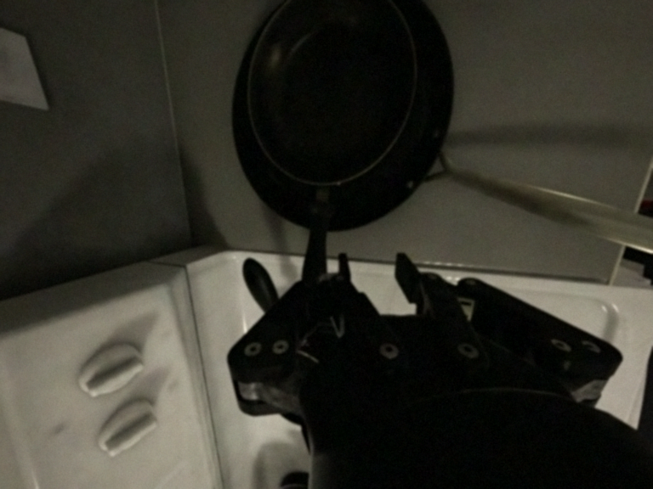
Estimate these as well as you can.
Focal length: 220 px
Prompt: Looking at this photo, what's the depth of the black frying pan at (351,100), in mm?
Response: About 276 millimetres.

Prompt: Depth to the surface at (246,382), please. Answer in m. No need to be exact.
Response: Estimated at 0.08 metres.

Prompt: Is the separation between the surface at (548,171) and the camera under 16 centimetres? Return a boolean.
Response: False

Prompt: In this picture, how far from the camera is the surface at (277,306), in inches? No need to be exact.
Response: Roughly 4 inches.

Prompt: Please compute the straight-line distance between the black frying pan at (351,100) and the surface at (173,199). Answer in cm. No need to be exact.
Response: Around 34 centimetres.

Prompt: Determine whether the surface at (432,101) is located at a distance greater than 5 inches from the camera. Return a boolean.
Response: True

